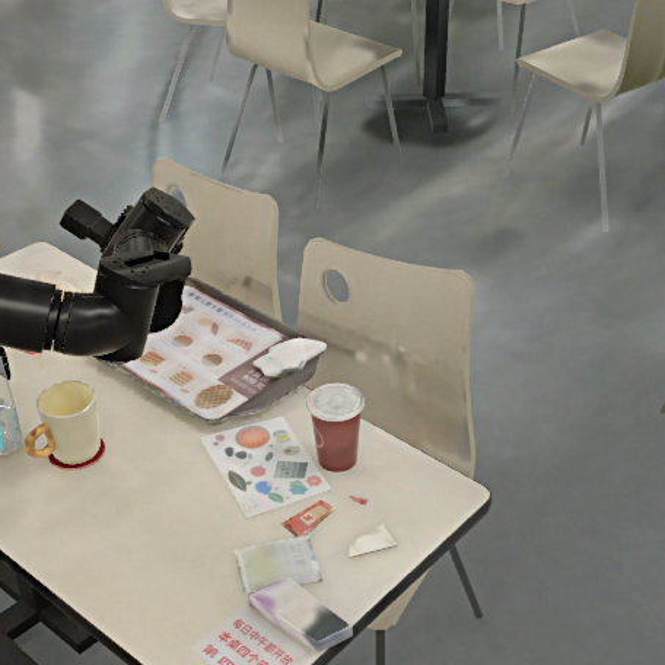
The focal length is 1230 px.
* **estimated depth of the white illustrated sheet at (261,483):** 1.94 metres
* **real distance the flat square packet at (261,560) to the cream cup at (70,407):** 0.45 metres
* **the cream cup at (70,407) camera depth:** 2.02 metres
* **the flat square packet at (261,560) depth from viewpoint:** 1.79 metres
